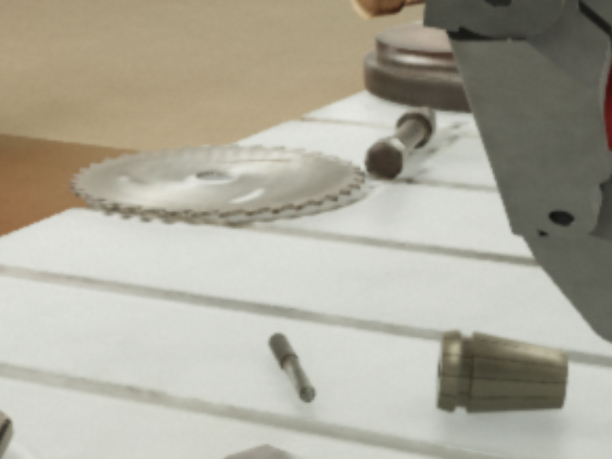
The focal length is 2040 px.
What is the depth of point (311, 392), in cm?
56.8
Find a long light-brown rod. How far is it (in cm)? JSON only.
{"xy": [365, 1], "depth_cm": 120.7}
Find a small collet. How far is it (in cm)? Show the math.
Location: (472, 359)
Opposite edges: (438, 369), (567, 382)
Size in pixels = √((567 - 438)² + (382 - 369)²) = 130 px
Actual size ≈ 3.5 cm
Distance from the camera = focal length × actual size / size in pixels = 2040 × 3.5 / 130 = 54.9 cm
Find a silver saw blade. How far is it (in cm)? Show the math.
Location: (252, 189)
Opposite edges: (69, 181), (364, 181)
Size in pixels = 364 - 69 = 295 px
Actual size ≈ 11.7 cm
Distance from the camera = focal length × actual size / size in pixels = 2040 × 11.7 / 295 = 80.9 cm
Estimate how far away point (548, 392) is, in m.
0.548
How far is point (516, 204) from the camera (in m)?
0.477
